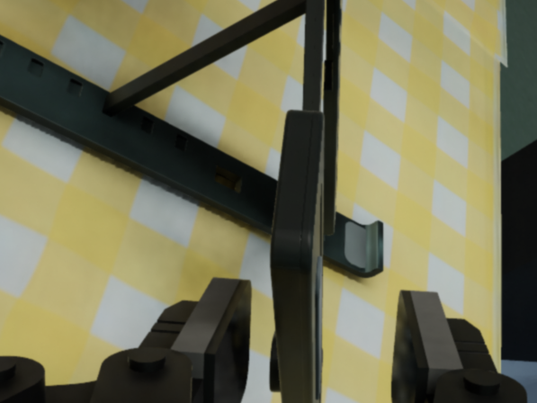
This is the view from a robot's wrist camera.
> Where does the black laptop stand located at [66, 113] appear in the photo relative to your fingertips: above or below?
above
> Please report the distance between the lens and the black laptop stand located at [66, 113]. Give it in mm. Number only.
327
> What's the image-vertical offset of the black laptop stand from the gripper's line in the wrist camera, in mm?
up: 18
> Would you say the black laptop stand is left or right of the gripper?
left
